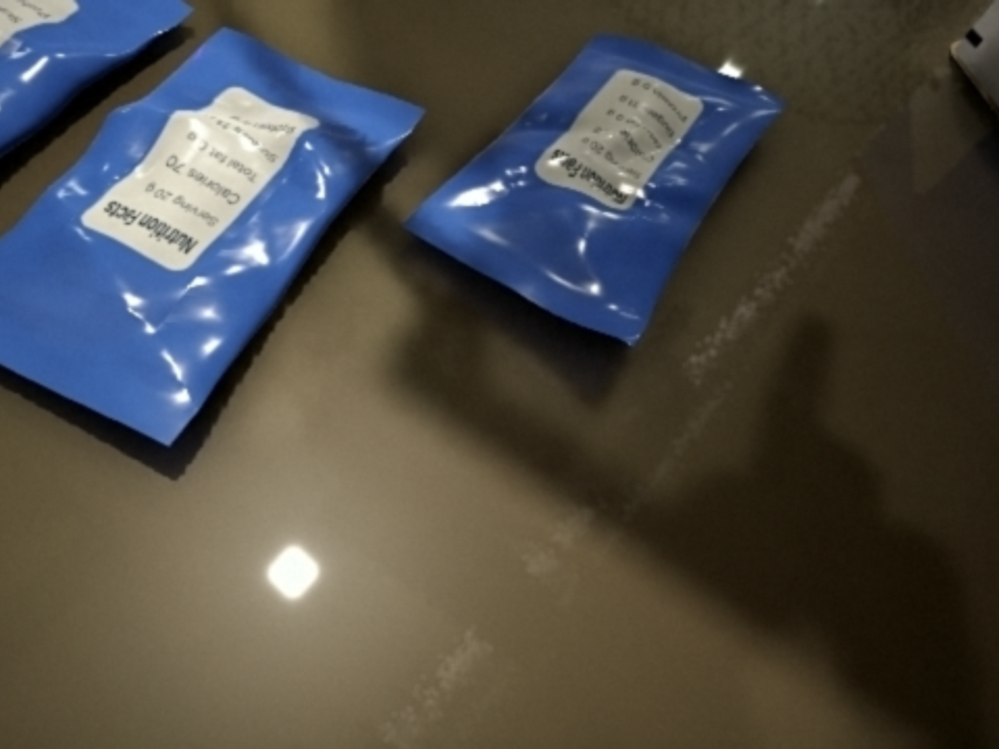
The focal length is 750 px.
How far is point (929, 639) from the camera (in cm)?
12.6
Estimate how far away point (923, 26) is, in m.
0.223
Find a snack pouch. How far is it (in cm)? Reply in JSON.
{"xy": [562, 234], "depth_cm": 14.4}
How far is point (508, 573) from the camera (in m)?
0.120
